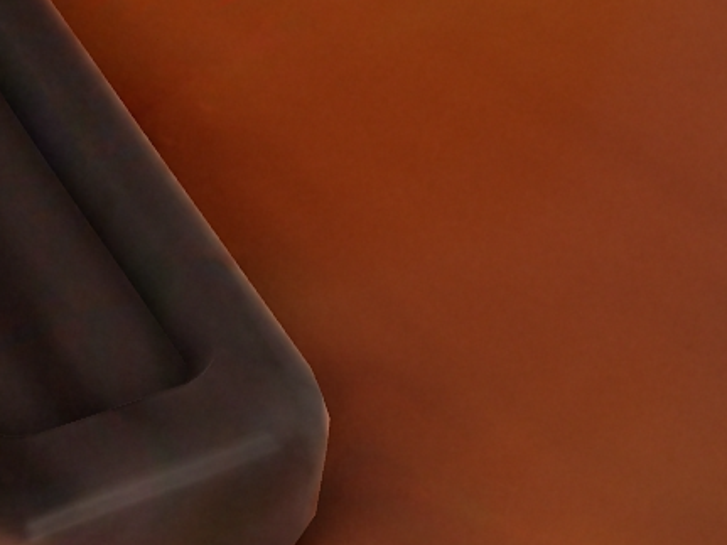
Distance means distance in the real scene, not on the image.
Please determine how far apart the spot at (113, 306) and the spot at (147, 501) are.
About 30 millimeters
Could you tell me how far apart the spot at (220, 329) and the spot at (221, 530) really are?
About 23 millimeters
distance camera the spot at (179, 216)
About 407 millimeters
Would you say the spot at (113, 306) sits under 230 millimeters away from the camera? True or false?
False
